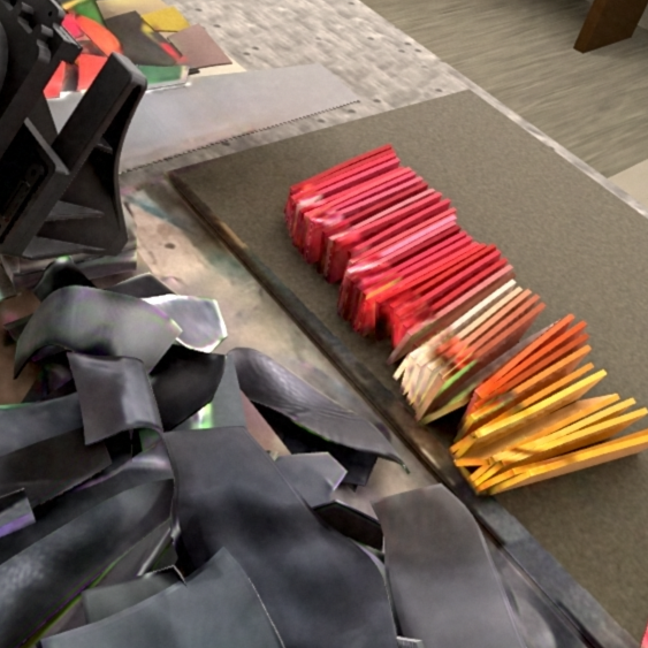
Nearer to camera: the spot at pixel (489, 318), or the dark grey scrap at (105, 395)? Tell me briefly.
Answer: The closer one is the dark grey scrap at (105, 395).
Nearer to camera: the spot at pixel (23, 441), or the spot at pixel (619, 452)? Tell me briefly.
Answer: The closer one is the spot at pixel (23, 441).
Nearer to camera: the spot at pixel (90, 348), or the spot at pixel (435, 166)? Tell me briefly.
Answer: The closer one is the spot at pixel (90, 348).
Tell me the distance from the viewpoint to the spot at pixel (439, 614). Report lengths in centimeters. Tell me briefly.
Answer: 27.1 cm from the camera.
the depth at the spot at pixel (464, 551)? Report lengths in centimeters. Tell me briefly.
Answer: 28.5 cm from the camera.
